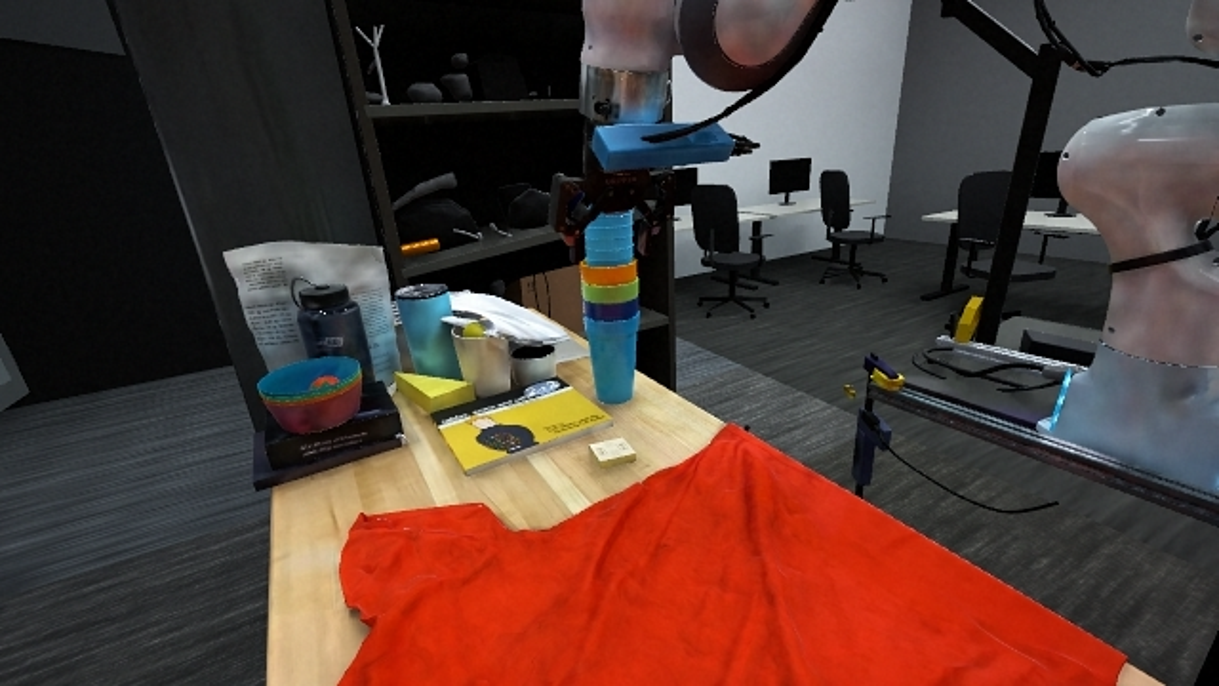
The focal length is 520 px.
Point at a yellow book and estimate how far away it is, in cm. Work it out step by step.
Position in the image: (477, 446)
Edge pixels: (447, 445), (586, 398)
Apparent size = sqrt((586 - 447)**2 + (445 - 398)**2) = 147 px
Real size ~ 22.6 cm
Depth = focal length * real size / apparent size = 520 * 22.6 / 147 = 79.9 cm
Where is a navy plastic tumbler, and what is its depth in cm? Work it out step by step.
Position in the image: (627, 307)
Edge pixels: (583, 311), (638, 309)
Apparent size = sqrt((638 - 583)**2 + (311 - 309)**2) = 55 px
Real size ~ 8.4 cm
Depth = focal length * real size / apparent size = 520 * 8.4 / 55 = 79.4 cm
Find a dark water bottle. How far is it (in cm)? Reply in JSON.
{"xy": [334, 307], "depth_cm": 81.0}
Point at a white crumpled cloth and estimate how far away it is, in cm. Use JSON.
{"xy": [509, 324], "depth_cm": 88.7}
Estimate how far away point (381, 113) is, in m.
1.35
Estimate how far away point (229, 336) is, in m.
1.22
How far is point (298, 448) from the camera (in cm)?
69.7
